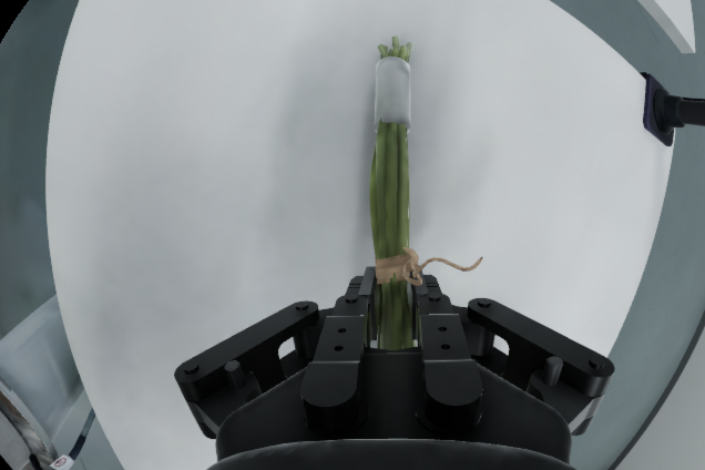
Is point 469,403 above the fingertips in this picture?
no
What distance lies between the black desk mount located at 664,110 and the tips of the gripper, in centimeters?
roughly 34.6 cm
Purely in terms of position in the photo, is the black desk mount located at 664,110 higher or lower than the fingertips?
higher
